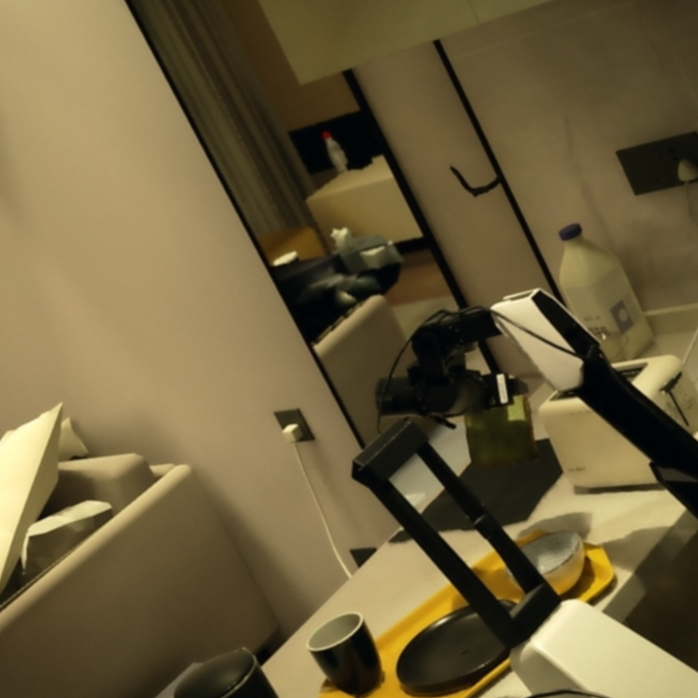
The milk bottle at (612, 297) sits deeper in the scene than the mug at (363, 674), by 0.67 m.
Looking through the camera, pixel (575, 428) is about 2.74 m away.
Of the two, pixel (678, 290) and pixel (649, 523), the one nearest the camera is pixel (649, 523).
Of pixel (450, 8) and pixel (243, 83), the shallower in depth is pixel (450, 8).
Pixel (381, 673) and pixel (597, 265) differ in depth, and the closer of them is pixel (381, 673).
The segment joining the mug at (363, 674) and pixel (649, 523) has a length of 0.48 m.
The real-world distance between pixel (575, 428) and the milk bottle at (612, 297) is approximately 0.52 m.
The segment joining pixel (597, 265) and pixel (381, 673) has a length of 0.96 m.
